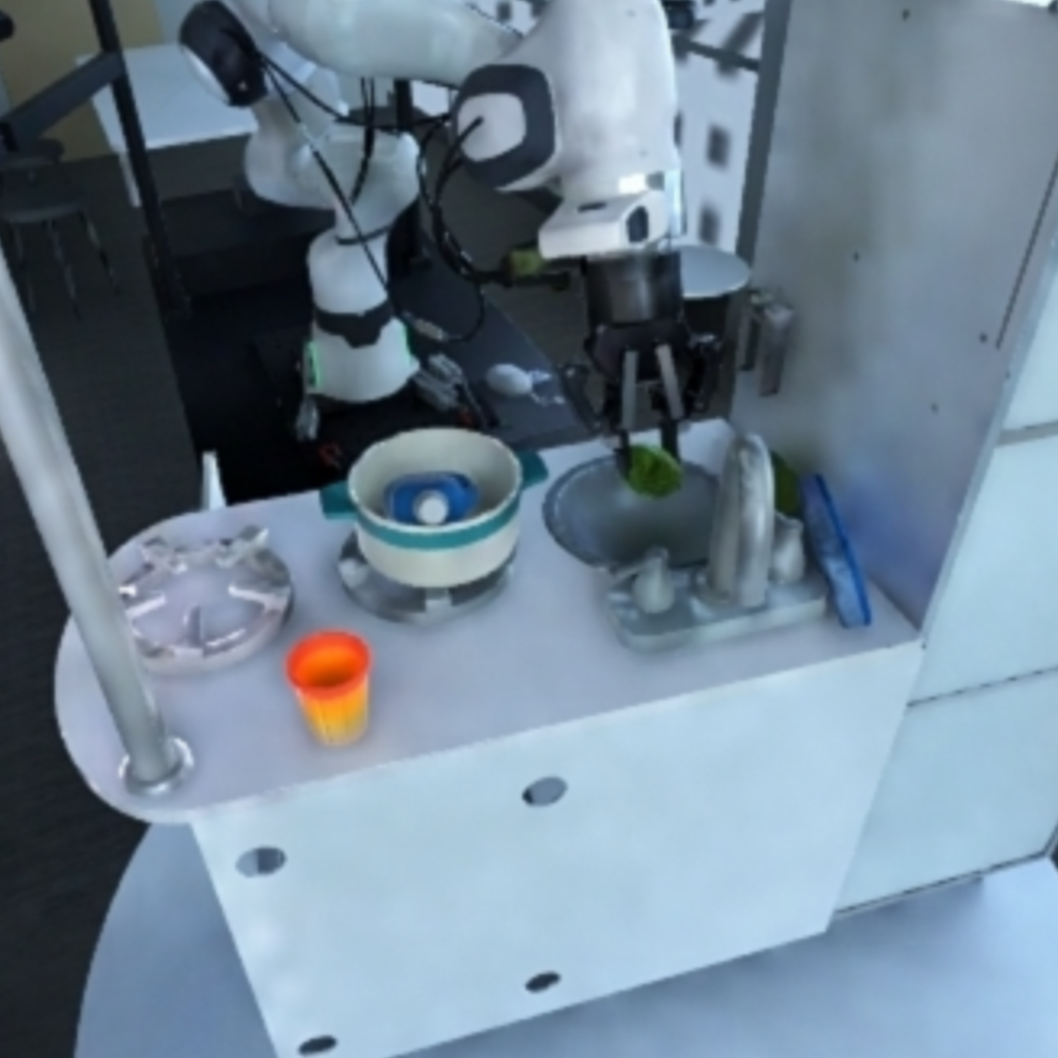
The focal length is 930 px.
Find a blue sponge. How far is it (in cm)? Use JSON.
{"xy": [840, 562], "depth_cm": 60.9}
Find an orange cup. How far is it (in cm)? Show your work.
Pixel: (340, 691)
Opposite edges: (329, 632), (329, 745)
Size in pixels = 745 − 632 = 113 px
Actual size ≈ 6.9 cm
Depth = focal length × actual size / size in pixels = 930 × 6.9 / 113 = 56.8 cm
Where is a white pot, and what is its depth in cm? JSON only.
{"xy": [398, 546], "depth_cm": 62.9}
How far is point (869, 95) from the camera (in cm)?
58.8
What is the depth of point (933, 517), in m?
0.601
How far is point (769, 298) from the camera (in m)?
0.744
